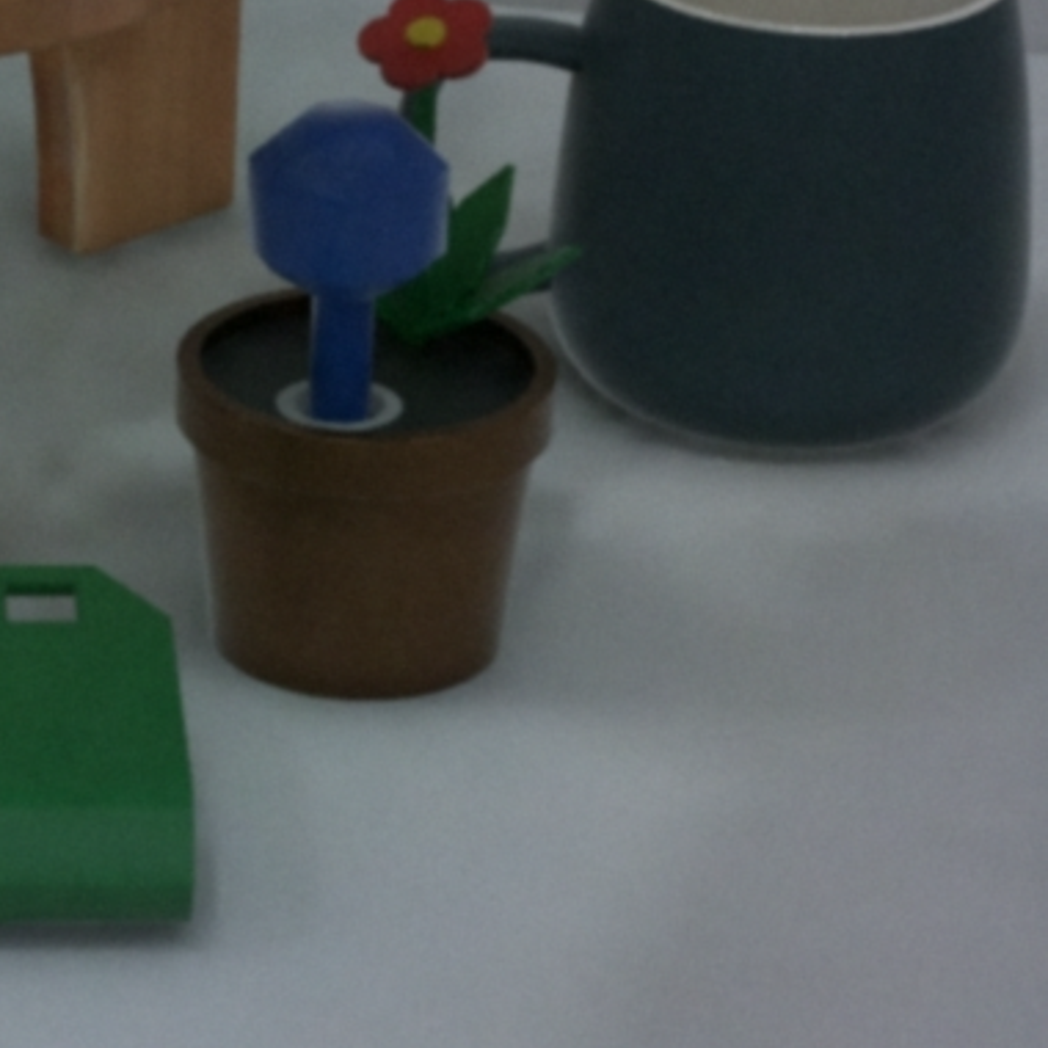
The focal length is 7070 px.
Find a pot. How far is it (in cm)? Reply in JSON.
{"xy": [420, 536], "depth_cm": 122.2}
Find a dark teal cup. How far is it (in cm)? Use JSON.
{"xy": [787, 249], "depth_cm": 130.6}
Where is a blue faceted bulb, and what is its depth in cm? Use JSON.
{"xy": [348, 241], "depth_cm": 120.1}
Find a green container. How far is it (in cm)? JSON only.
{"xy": [4, 823], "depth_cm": 114.9}
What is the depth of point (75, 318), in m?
1.387
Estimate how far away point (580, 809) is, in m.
1.205
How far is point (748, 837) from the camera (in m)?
1.197
